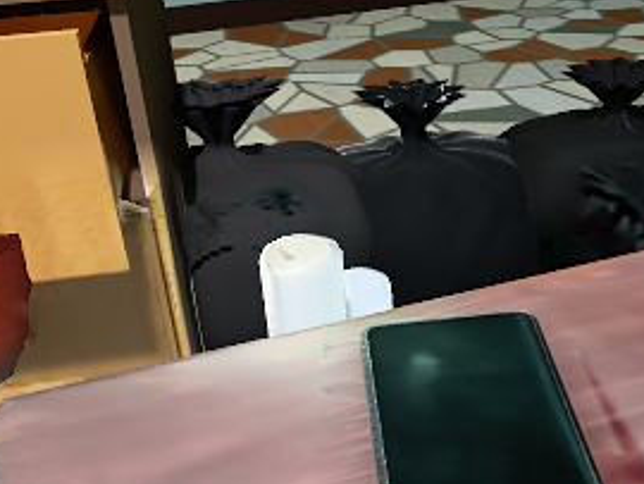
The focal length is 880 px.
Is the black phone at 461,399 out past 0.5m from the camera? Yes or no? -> No
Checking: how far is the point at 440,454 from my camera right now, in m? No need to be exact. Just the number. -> 0.3
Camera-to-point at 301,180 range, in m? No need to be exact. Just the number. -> 1.4
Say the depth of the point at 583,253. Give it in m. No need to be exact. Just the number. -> 1.5
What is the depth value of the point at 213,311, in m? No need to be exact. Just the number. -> 1.3
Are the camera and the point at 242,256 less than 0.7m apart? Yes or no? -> No
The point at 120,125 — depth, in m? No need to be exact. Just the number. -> 1.2
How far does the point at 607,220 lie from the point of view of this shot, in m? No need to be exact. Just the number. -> 1.5
